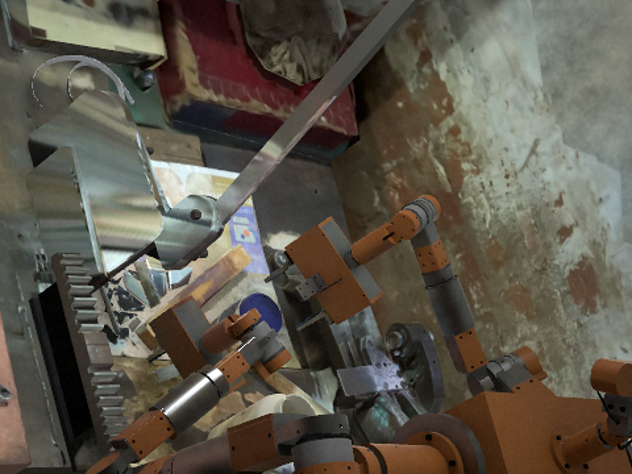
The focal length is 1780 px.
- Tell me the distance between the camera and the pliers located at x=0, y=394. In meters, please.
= 2.56
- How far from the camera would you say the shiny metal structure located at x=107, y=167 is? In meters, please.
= 2.75
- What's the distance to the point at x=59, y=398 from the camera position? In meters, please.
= 2.70
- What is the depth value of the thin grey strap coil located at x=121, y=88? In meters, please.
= 3.06
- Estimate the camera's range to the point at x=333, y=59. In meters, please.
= 3.33
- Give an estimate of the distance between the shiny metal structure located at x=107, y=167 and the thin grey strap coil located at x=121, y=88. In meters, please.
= 0.34
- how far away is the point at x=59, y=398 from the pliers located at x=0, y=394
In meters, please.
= 0.15
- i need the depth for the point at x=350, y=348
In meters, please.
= 3.07
